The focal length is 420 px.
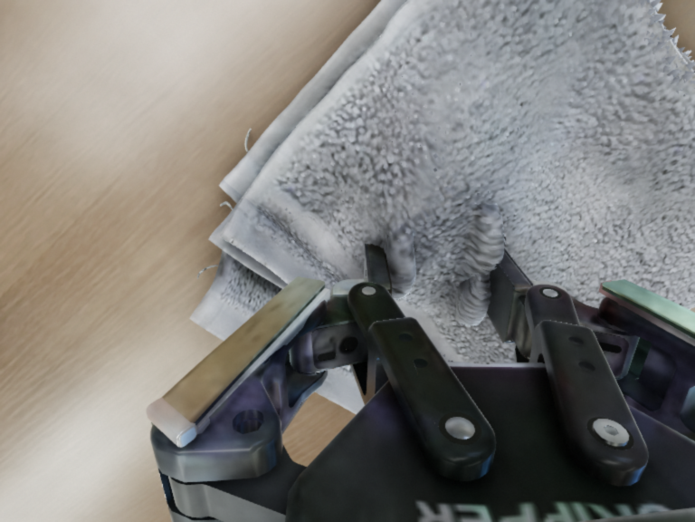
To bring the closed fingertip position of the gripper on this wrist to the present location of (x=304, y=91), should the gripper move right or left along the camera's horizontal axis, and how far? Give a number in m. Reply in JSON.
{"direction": "left", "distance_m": 0.049}

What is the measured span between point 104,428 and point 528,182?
0.791ft

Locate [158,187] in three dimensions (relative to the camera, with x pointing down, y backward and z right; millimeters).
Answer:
(-30, -172, -77)

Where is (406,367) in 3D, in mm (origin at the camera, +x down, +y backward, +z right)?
(22, -86, 12)

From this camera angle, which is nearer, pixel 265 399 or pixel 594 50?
pixel 265 399

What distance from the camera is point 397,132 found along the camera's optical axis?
13.5 cm

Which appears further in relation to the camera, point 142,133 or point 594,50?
point 142,133

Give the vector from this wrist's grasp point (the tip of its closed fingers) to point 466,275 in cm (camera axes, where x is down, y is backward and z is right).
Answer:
(0.4, 1.0, 1.2)

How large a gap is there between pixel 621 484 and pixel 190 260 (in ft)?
0.55

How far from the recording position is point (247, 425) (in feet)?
0.27

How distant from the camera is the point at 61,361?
209mm

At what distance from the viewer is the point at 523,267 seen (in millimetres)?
164

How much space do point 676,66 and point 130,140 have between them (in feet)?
0.63

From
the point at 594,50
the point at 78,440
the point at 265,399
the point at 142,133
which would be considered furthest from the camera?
the point at 78,440

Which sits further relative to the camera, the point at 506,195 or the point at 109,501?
the point at 109,501

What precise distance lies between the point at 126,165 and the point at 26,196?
0.149 ft

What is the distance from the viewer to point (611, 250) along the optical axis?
0.550 feet

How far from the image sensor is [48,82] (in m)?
0.16

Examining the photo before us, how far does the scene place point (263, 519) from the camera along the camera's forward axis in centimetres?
7.4

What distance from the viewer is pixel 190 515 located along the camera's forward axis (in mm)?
80

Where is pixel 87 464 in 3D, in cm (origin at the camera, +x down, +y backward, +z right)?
(11.5, -24.0, -14.7)

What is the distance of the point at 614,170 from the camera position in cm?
15.5

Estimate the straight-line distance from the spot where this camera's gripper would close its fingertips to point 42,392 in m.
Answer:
0.21

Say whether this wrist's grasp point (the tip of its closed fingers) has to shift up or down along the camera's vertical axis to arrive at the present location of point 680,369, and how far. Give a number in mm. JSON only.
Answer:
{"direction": "down", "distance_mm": 25}

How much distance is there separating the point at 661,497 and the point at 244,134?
158 mm

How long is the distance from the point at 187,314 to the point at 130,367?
0.05 meters

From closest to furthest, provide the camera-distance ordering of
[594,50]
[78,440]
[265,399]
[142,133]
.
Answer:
[265,399] < [594,50] < [142,133] < [78,440]
